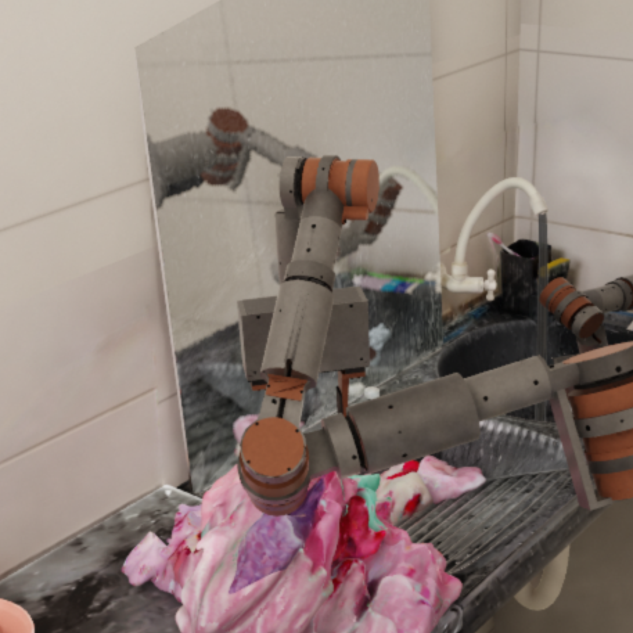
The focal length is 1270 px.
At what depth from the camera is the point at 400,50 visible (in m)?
2.09

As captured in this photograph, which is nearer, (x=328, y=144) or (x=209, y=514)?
(x=209, y=514)

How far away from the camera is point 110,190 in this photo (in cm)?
164.7

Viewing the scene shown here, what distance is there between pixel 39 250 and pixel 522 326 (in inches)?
45.30

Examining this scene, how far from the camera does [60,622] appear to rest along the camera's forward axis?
153.3cm

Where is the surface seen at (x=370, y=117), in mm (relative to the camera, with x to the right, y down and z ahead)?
(86, -319, 2054)

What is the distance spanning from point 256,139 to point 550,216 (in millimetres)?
840

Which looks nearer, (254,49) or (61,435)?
(61,435)

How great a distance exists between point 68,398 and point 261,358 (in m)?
0.35

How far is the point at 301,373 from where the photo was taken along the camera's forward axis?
1255 millimetres

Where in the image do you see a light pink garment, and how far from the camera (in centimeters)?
(441, 485), 199.8 centimeters

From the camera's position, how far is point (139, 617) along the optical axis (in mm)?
1542

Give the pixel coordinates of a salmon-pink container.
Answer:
(11, 617)

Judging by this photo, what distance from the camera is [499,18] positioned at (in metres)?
2.34

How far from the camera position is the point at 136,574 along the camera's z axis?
1608mm

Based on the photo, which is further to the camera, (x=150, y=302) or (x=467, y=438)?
(x=150, y=302)

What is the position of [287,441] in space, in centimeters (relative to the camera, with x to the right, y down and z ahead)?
(-2.9, 12.3, 123.9)

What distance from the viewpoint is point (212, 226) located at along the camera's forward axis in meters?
1.80

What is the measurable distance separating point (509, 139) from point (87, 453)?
1.14 metres
